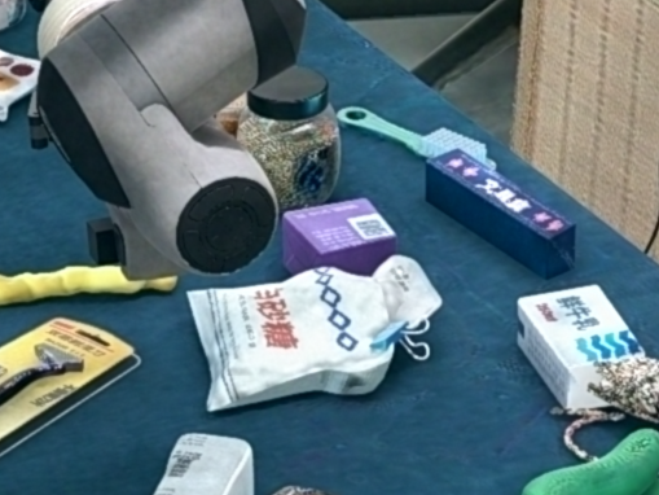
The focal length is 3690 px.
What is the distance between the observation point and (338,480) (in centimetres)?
261.8

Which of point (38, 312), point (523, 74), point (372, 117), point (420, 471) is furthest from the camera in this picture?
point (523, 74)

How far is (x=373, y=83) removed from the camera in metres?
3.170

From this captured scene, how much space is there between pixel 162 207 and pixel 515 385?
477mm

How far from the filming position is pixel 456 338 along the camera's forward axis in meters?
2.789

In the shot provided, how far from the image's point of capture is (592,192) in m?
4.049

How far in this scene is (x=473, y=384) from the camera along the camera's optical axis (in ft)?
8.959

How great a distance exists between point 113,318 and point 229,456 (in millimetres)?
313

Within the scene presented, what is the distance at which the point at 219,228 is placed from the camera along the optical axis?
234.4cm

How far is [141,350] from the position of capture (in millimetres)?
2780

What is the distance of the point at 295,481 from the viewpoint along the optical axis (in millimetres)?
2617

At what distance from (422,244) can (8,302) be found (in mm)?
333

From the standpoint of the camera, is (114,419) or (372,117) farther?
(372,117)

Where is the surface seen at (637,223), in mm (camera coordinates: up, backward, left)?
(26, -3977, -333)

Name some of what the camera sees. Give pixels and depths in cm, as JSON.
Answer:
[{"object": "white bag", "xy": [289, 331], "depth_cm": 272.2}, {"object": "razor", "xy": [5, 402], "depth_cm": 268.8}]

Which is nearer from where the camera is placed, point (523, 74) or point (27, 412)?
point (27, 412)

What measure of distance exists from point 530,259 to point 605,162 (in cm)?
115.2

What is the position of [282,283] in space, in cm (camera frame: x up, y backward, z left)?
(-2.7, -276.5, 3.5)
